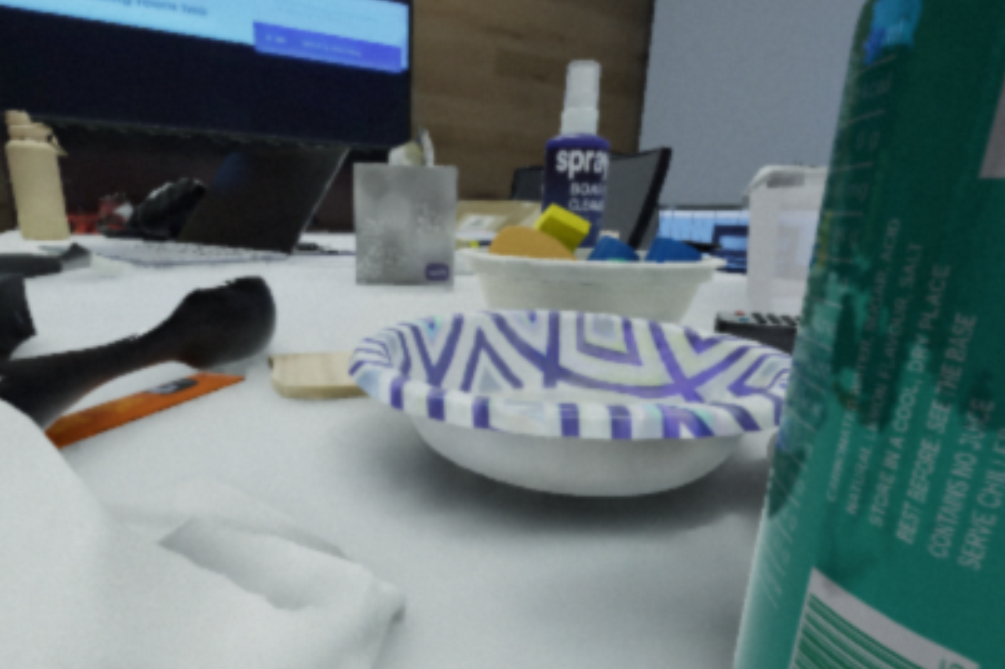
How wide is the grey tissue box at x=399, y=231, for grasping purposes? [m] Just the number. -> 0.113
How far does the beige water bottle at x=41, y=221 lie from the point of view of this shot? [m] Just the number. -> 1.298
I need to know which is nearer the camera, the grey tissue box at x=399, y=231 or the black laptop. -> grey tissue box
